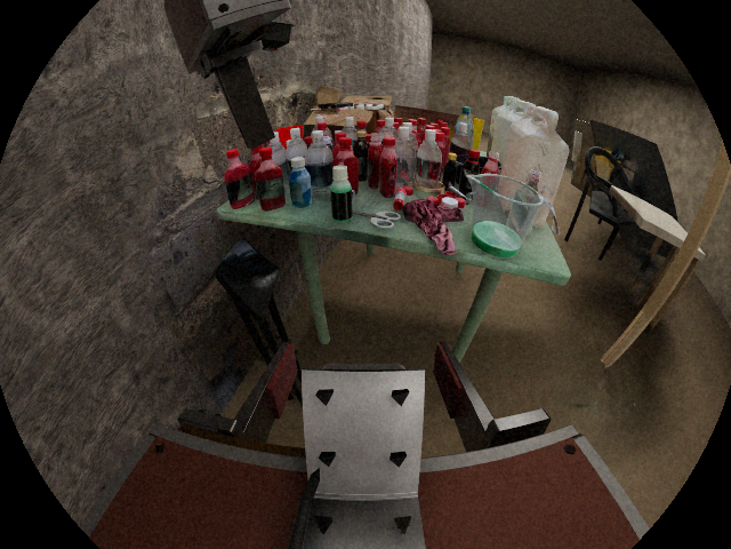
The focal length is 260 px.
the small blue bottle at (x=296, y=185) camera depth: 59 cm
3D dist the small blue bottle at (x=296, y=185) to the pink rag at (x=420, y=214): 30 cm
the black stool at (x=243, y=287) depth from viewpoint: 56 cm
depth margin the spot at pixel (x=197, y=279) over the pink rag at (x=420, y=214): 15 cm
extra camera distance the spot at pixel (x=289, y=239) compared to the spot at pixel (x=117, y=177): 82 cm
